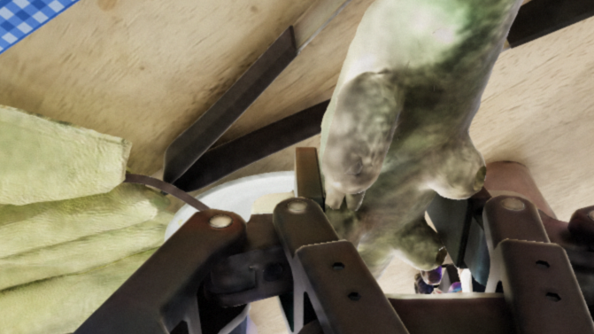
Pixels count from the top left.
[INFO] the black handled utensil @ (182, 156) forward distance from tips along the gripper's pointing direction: 11.4cm
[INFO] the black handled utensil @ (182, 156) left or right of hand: Left
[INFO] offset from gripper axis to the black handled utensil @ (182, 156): 8.4cm to the left, 5.0cm down
